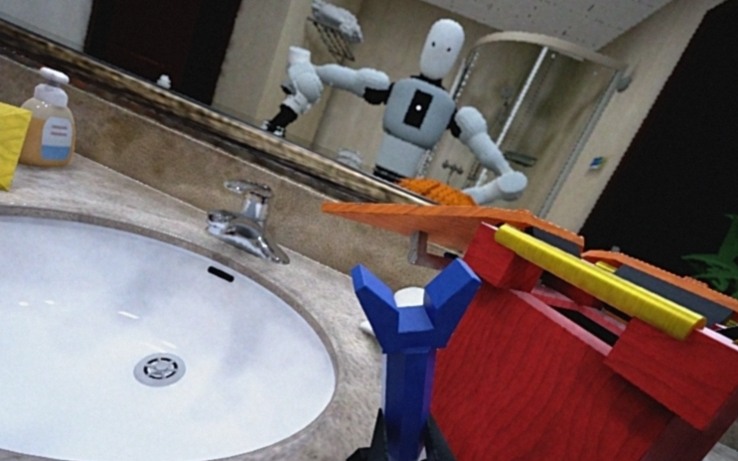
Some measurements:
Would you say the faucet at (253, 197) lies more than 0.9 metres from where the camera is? no
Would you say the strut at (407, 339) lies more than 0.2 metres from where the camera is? no
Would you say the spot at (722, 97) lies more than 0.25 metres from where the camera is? yes
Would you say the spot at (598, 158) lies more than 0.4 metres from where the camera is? yes
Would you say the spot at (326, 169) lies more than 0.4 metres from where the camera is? yes
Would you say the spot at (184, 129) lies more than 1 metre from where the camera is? no
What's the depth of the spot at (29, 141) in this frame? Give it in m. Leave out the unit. 0.49
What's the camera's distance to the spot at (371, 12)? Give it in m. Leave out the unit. 0.52
